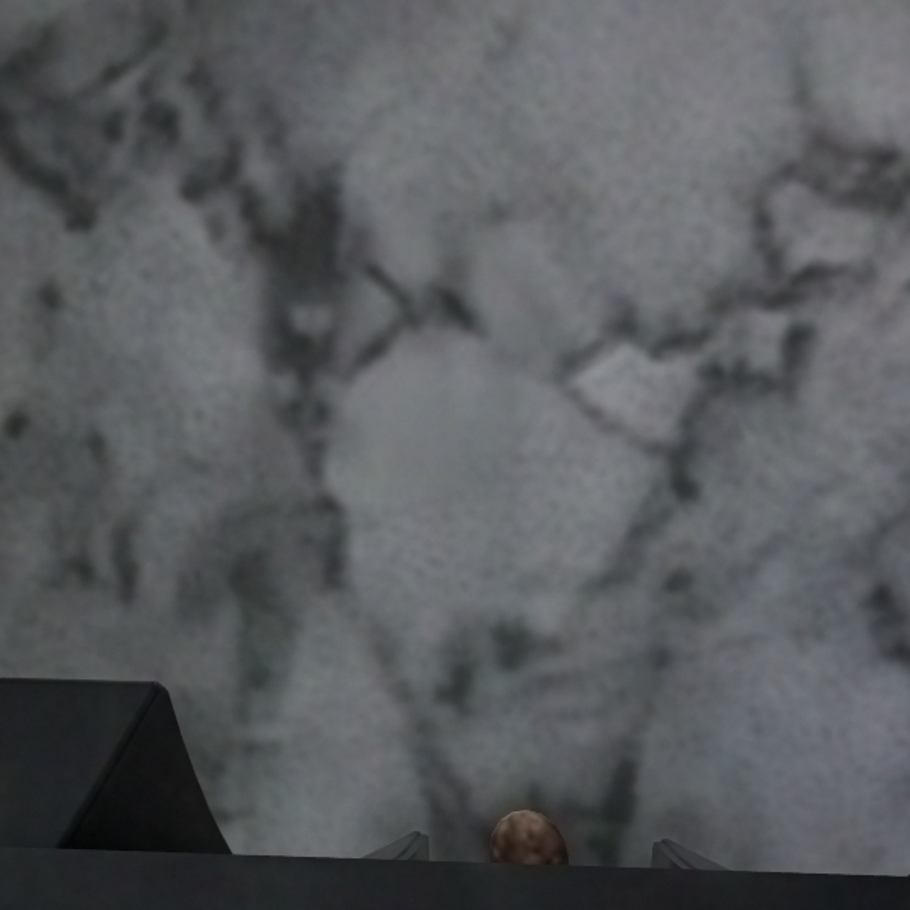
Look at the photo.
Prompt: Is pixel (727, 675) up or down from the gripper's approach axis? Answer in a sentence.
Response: For pointing at pixel (727, 675), the required vertical shift in the gripper's own frame is up.

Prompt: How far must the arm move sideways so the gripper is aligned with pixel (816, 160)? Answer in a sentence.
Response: The side-to-side move that centers the gripper on pixel (816, 160) is 1.5 inches to the right.

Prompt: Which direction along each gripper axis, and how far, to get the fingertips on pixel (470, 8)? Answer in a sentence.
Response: Reaching pixel (470, 8) means the fingers travel 0.5 inches to the left, 4.6 inches up and 1.8 inches forward.

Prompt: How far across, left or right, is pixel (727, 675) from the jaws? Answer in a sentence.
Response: The lateral shift required before the jaws line up with pixel (727, 675) is 1.1 inches to the right.

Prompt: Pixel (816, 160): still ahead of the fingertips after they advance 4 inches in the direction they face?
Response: no

